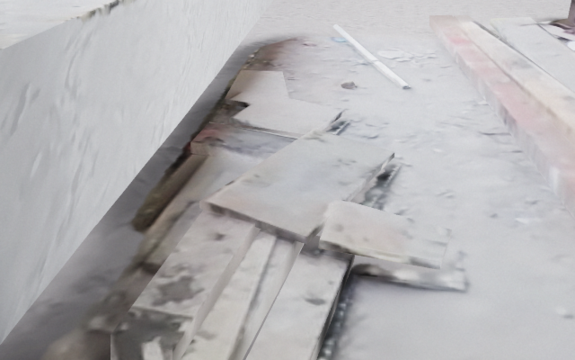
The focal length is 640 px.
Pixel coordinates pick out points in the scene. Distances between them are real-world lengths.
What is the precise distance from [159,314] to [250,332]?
0.101 metres

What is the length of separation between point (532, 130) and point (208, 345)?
922mm

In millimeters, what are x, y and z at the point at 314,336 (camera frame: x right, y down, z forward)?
(29, 172, 703)

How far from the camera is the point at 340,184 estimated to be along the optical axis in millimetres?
1028

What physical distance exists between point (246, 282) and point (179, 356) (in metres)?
0.139

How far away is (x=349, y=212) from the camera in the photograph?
92.5cm

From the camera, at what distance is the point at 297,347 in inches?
26.79

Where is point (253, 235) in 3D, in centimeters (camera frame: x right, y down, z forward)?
(-4.6, 7.6, 87.7)

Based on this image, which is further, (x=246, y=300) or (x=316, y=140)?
(x=316, y=140)

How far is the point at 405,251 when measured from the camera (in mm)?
849

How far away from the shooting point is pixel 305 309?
74.5 cm

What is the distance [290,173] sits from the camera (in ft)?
3.427

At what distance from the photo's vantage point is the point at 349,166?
1.111 meters

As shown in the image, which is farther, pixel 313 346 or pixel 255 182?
pixel 255 182

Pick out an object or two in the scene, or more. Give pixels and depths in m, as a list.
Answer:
- pale wooden batten (544, 91): 1.410 m
- white pipe (375, 59): 1.962 m
- off-white broken board (296, 117): 1.358 m
- red wooden beam (529, 131): 1.304 m
- small rectangular board (353, 222): 0.901 m
- large grey board (292, 183): 1.007 m

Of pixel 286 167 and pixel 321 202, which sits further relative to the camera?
pixel 286 167

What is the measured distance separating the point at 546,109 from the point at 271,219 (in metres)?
0.774

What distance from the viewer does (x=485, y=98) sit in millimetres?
1623
